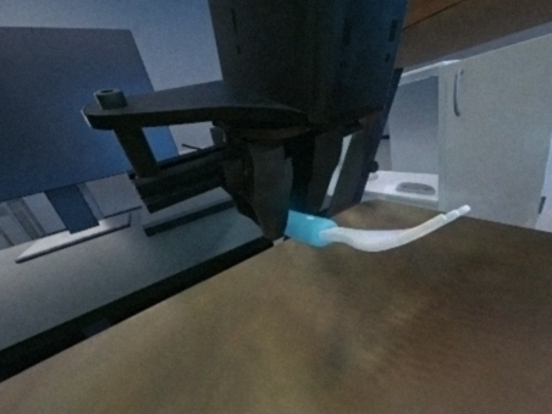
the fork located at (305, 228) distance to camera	0.093 meters
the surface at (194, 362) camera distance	0.104 meters
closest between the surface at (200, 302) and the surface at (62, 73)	the surface at (200, 302)
